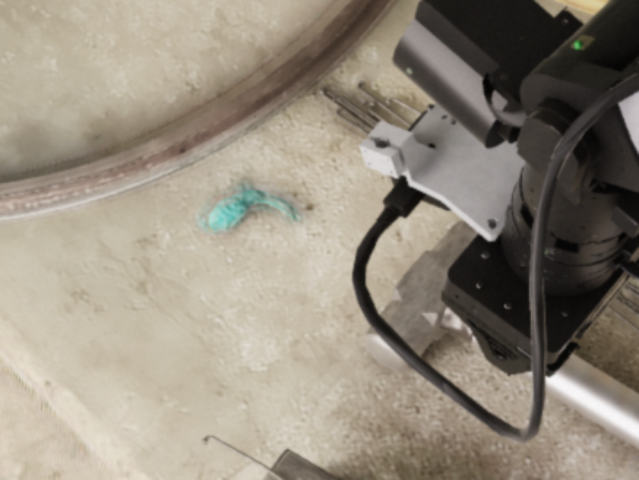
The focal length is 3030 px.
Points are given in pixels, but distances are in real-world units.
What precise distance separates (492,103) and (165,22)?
1.313ft

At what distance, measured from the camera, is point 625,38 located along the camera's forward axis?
49.86 inches

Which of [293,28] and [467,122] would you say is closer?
[467,122]

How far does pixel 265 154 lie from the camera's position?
163.3 centimetres

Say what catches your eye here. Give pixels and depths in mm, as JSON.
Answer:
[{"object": "turquoise scrap", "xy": [231, 208], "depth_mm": 1601}]

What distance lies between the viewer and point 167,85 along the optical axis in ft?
5.45

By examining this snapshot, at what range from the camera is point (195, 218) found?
5.299 ft

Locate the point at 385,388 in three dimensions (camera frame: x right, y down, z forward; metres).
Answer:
(0.034, 0.076, 1.555)

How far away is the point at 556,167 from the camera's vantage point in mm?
1237

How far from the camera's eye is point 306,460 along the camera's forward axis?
58.10 inches

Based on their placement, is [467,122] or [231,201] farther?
[231,201]

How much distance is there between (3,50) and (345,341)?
0.27m

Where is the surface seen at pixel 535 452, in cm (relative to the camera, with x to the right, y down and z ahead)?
(10.9, 10.7, 153.0)

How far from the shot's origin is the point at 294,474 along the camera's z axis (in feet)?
4.82

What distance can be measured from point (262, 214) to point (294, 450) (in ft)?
0.47

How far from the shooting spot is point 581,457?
1.53 meters

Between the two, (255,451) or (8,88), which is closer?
(255,451)

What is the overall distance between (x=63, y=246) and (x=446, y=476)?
246 mm
